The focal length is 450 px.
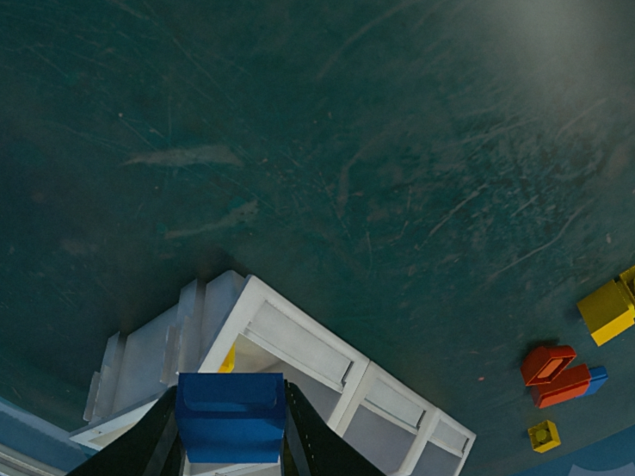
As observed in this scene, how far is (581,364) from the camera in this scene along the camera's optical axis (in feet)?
1.384

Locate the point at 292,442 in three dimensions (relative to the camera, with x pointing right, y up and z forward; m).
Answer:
(-0.005, -0.054, 0.109)

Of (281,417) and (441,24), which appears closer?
(281,417)

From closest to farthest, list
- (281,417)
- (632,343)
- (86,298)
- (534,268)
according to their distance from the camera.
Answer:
1. (281,417)
2. (86,298)
3. (534,268)
4. (632,343)

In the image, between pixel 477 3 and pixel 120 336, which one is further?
pixel 120 336

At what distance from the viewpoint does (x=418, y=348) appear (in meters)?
0.352

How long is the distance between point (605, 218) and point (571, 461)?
72.6cm

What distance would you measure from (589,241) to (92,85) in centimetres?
32.4

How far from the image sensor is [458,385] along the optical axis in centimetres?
41.0

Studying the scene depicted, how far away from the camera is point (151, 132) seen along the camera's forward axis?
0.197 m

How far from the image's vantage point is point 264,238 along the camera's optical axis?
25.3cm

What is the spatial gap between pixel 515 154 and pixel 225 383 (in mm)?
194

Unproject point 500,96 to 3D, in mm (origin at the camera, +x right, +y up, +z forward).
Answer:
(92, 69, 204)

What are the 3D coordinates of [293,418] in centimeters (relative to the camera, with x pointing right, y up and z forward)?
(-0.5, -4.6, 10.9)

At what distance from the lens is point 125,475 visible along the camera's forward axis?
7.6 centimetres

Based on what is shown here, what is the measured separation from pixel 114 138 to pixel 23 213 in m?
0.082

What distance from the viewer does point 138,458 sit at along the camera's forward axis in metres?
0.084

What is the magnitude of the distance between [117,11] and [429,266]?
0.748ft

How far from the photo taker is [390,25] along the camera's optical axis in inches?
6.93

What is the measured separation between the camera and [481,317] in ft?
1.087

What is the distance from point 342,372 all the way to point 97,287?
0.172 meters

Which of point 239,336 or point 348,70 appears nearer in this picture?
point 348,70

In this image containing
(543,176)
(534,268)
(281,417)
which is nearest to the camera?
(281,417)
